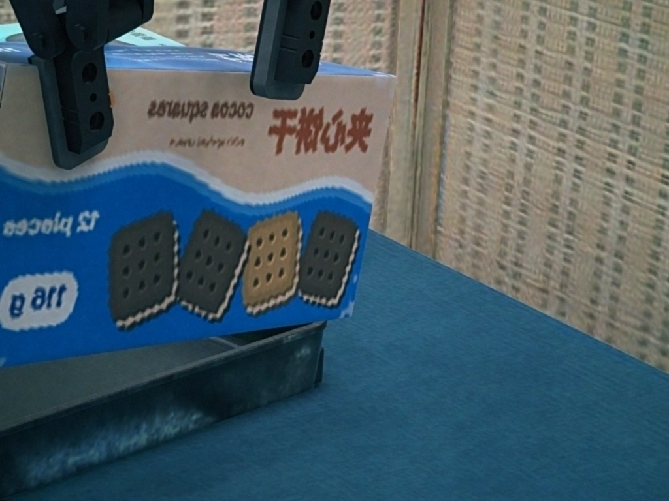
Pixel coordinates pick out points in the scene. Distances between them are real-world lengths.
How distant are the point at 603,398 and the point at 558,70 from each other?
552 mm

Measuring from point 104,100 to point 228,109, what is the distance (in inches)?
2.98

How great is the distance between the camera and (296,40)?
22.74 inches

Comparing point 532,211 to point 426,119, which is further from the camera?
point 426,119

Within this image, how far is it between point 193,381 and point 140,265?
26.4cm

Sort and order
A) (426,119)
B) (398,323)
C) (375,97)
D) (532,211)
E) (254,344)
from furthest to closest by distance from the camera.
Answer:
(426,119) > (532,211) > (398,323) > (254,344) > (375,97)

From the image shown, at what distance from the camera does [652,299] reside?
53.62 inches

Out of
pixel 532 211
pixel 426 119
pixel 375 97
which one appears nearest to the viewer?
pixel 375 97

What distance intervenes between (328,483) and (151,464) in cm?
8.2

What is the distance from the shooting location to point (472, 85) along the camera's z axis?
1.54 m

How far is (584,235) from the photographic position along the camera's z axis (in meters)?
1.43

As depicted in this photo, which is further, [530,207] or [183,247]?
[530,207]

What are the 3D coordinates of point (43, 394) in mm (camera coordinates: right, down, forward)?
(-145, 72, 884)

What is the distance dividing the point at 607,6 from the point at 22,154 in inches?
35.69

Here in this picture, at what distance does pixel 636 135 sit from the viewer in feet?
4.46

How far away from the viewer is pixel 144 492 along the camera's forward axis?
0.80m

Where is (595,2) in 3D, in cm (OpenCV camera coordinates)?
(20.2, -19.2, 138.1)

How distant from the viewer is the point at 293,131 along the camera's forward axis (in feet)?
2.10

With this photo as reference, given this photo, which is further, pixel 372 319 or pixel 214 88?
pixel 372 319

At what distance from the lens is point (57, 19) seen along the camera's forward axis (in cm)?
51.5

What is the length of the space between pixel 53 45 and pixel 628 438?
45.7cm

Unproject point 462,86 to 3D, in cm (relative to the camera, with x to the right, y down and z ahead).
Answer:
(11.1, -14.3, 155.4)

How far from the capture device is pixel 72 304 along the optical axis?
56.5cm
